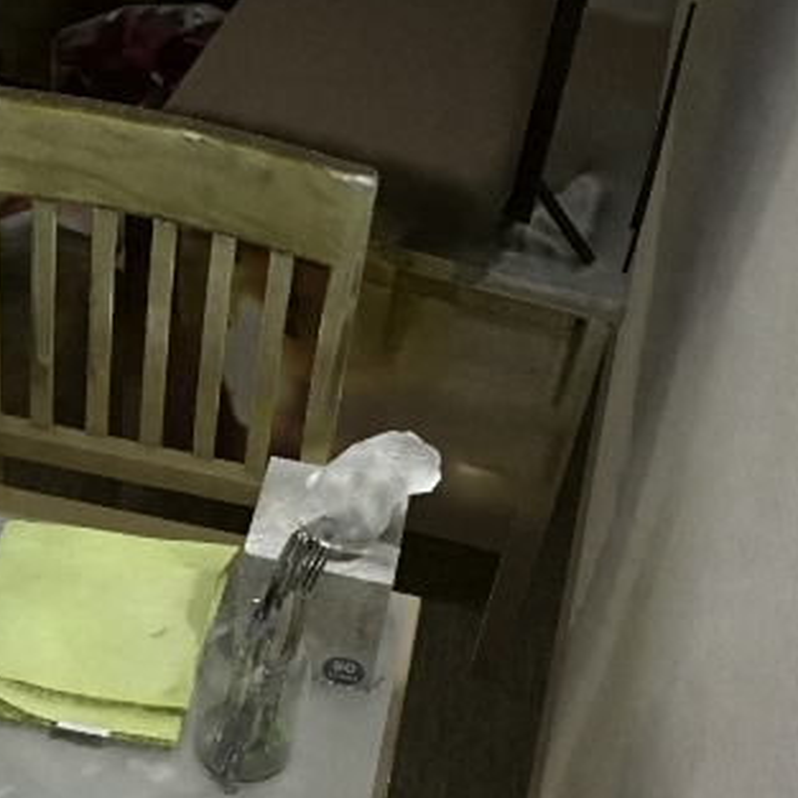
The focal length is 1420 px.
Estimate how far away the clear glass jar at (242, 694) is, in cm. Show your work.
Real size ≈ 7.9 cm
Edges: (194, 691), (307, 700)
Size in the image = √((307 - 194)² + (700 - 691)²) = 113 px
Distance from the camera = focal length × real size / size in the image = 1420 × 7.9 / 113 = 99.3 cm
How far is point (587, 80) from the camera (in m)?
1.995
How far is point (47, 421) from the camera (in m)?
1.604
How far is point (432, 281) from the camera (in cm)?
169.0
